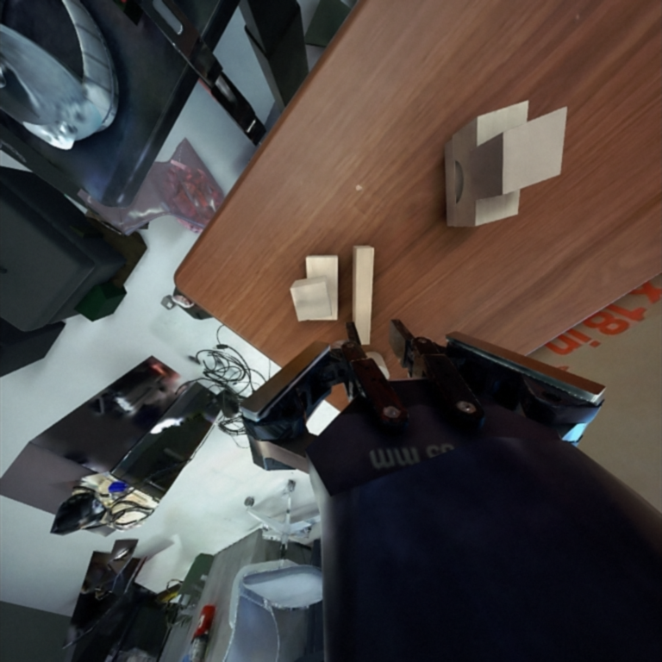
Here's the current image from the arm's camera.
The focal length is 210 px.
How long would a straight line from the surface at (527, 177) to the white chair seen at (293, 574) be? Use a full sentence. The segment joining the surface at (527, 177) and the white chair seen at (293, 574) has a length of 207.6 centimeters.
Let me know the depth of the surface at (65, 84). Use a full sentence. The range from the camera to the surface at (65, 84) is 15.3 centimeters.
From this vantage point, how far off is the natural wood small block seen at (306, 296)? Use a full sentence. Looking through the camera, the natural wood small block seen at (306, 296) is about 17.3 centimeters away.
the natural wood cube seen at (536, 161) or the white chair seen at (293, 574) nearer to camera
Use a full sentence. Comparing the natural wood cube seen at (536, 161) with the white chair seen at (293, 574), the nearer to the camera is the natural wood cube.
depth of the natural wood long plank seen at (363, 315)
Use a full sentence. From the viewpoint of this photo, the natural wood long plank seen at (363, 315) is 19.7 centimeters away.
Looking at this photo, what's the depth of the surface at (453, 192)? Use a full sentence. Relative to the camera, the surface at (453, 192) sits at a depth of 16.9 centimeters.
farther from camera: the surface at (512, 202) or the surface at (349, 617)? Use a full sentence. Depth comparison of the surface at (512, 202) and the surface at (349, 617): the farther is the surface at (512, 202).
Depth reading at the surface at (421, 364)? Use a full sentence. The surface at (421, 364) lies at roughly 10.3 centimeters from the camera.
